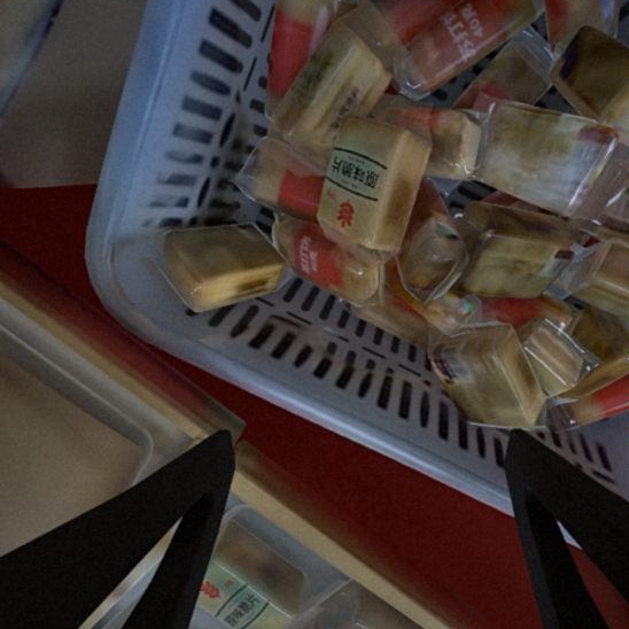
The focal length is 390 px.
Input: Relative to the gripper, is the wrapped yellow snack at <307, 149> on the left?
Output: Yes
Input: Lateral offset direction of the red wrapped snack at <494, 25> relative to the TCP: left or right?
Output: Easy: right.
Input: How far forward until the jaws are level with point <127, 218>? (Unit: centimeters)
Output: 12.5 cm forward.
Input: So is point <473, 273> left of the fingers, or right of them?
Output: I'm going with right.
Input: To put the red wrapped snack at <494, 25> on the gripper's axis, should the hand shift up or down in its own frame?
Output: Move up.
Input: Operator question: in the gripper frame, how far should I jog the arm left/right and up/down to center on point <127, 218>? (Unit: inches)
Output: It's 5.3 in to the left and 1.4 in up.
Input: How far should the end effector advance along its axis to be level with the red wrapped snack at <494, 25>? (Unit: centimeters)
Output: 18.7 cm forward.
